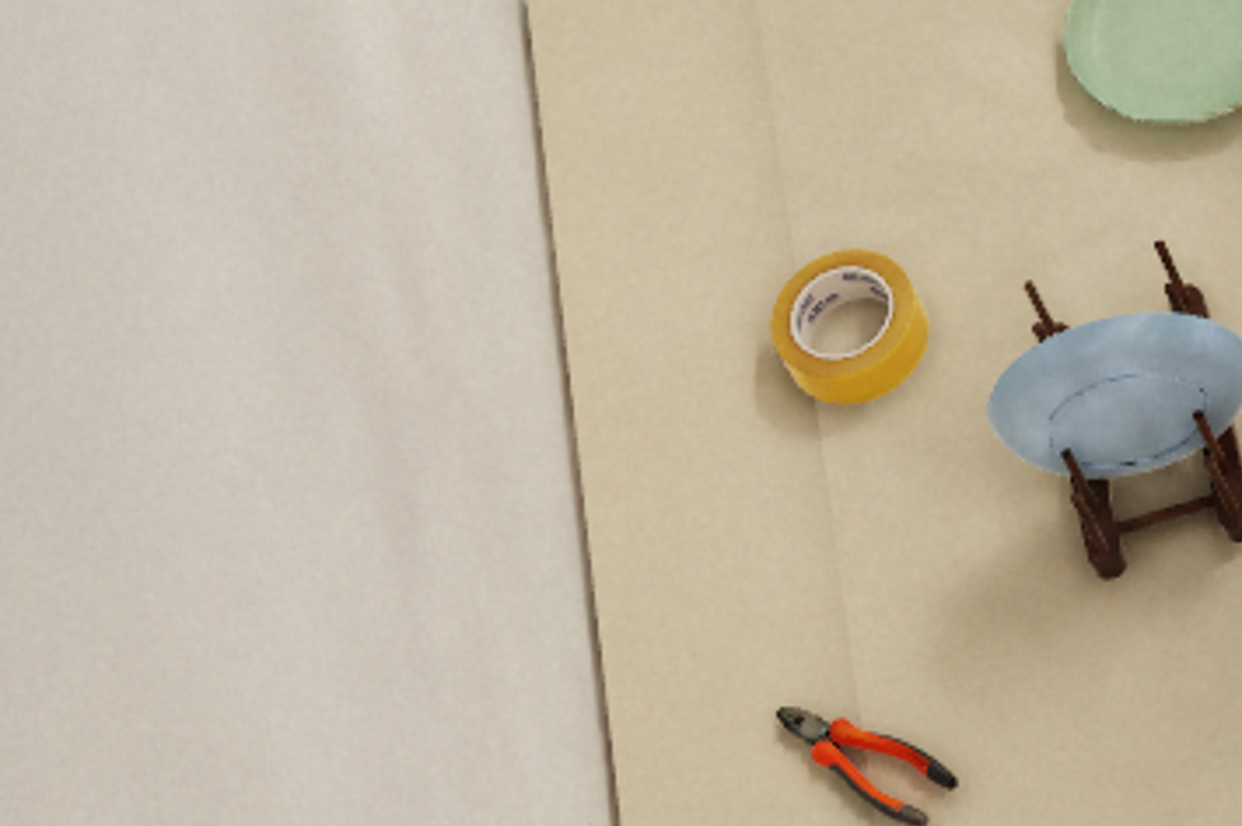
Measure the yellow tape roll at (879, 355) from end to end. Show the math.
Actual span: about 11.8 cm
Edges: (811, 262), (889, 391)
Span in the image = sqrt((889 - 811)^2 + (391 - 262)^2) = 151 px
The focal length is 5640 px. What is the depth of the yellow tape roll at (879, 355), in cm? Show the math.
Distance from the camera = focal length * actual span / span in the image = 5640 * 11.8 / 151 = 440.7 cm
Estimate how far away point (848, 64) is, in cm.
441.1
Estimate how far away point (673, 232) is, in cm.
439.8
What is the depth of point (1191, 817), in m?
3.98
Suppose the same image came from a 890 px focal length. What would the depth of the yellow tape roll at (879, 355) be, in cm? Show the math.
Distance from the camera = focal length * actual span / span in the image = 890 * 11.8 / 151 = 69.5 cm
